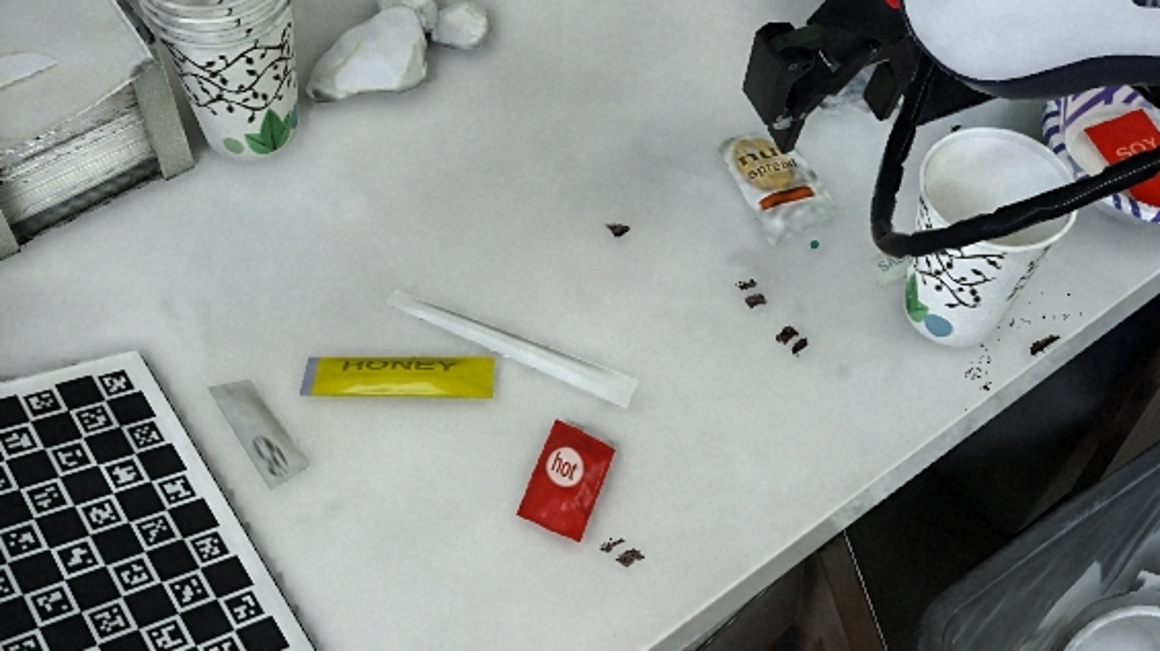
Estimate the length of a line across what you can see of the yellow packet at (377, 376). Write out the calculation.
Physical size ≈ 10.7 cm
Opposite edges: (303, 376), (492, 376)
Size in the image = 492 - 303 = 189 px
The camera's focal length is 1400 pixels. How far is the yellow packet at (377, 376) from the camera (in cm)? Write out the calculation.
Depth = focal length × physical size / size in the image = 1400 × 10.7 / 189 = 79.3 cm
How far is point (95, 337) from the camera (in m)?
0.808
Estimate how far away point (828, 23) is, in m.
0.729
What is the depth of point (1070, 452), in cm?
155.9
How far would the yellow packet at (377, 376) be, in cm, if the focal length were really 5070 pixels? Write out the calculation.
Depth = focal length × physical size / size in the image = 5070 × 10.7 / 189 = 287.0 cm
